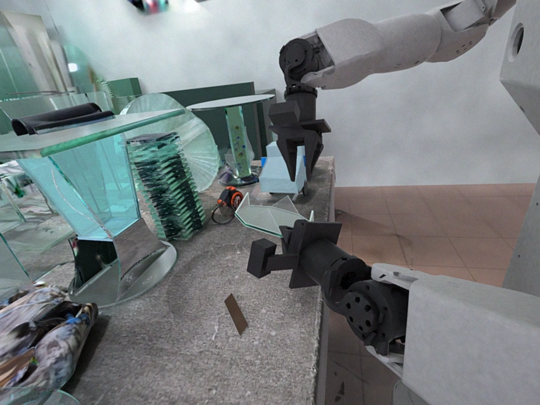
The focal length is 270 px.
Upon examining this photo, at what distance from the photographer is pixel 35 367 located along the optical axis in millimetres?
331

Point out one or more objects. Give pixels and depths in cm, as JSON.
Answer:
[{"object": "round glass stand", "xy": [244, 157], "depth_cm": 91.3}, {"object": "black curved tube", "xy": [89, 116], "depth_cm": 44.7}, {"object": "flat brown strip", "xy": [230, 301], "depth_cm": 43.8}]

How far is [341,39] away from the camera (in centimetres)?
48.3

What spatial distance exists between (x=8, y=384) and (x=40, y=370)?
0.03m

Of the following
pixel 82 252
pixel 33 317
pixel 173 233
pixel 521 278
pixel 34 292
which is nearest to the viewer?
pixel 521 278

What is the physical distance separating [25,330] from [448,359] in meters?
0.49

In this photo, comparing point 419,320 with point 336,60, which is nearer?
point 419,320

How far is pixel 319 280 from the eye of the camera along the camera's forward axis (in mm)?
335

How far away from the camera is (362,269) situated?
33.5 centimetres

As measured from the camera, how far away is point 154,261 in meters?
0.56

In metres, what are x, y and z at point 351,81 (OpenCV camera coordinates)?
(0.168, -0.248, 0.545)

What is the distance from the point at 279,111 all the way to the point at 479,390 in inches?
14.60

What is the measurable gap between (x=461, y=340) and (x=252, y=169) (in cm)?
87.3

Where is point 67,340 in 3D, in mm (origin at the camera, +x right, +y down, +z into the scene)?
(-272, 185, 356)

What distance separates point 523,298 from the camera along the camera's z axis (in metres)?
0.21

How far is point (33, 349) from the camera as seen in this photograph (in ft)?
1.10

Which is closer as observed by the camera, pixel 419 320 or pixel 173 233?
pixel 419 320

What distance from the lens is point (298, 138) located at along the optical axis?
47.1 centimetres
